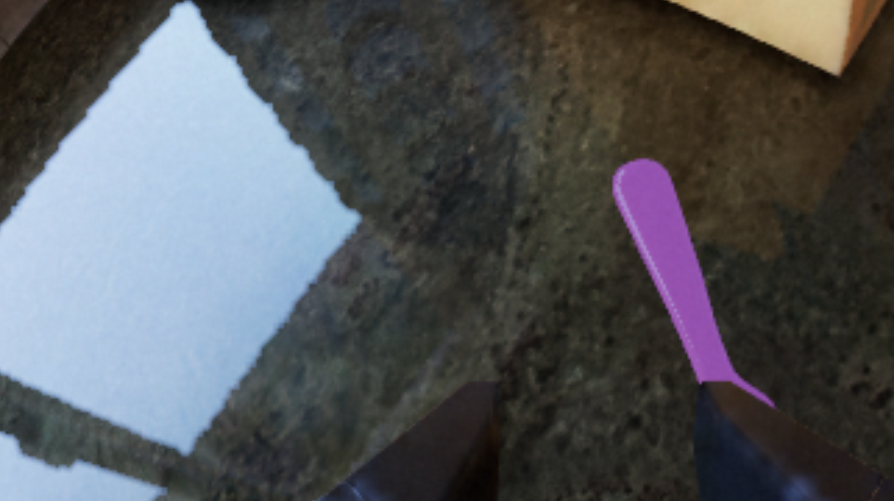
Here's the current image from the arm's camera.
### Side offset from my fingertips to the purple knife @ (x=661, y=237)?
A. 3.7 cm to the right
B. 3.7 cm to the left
A.

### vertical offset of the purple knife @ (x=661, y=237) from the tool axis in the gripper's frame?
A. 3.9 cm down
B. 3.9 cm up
A.

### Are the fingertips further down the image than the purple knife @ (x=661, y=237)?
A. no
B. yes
B.

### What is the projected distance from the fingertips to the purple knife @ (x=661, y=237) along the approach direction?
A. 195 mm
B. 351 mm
A.

